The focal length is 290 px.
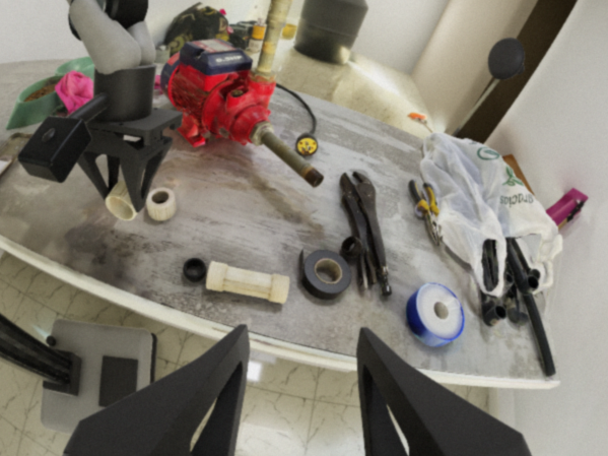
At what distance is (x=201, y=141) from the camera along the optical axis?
0.446 meters

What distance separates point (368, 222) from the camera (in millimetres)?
420

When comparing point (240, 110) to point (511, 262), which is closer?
point (240, 110)

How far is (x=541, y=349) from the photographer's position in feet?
1.199

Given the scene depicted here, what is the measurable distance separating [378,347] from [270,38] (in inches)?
15.14

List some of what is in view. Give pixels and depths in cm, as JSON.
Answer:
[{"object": "water pump", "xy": [230, 100], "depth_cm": 36.8}, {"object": "dark locking pliers", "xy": [356, 204], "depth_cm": 43.6}, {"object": "cream threaded coupling", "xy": [238, 278], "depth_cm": 29.2}, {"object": "black tape roll", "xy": [322, 288], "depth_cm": 32.3}, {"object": "white plastic bag", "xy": [495, 197], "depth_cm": 50.0}]

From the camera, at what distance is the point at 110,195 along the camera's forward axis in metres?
0.245

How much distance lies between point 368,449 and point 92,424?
83 millimetres

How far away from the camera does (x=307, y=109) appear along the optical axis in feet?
2.018

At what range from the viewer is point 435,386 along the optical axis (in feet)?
0.190

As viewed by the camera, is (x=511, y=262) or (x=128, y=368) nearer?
(x=511, y=262)

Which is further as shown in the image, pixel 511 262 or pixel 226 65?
pixel 511 262

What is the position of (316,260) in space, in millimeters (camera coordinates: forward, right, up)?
(345, 15, -39)

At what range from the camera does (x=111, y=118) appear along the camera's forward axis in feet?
0.623

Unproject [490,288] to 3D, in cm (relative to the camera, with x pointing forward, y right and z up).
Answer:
(39.5, 30.5, -9.3)

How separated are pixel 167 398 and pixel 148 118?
0.235 m

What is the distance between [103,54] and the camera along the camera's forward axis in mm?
155

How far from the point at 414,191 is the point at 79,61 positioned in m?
0.869
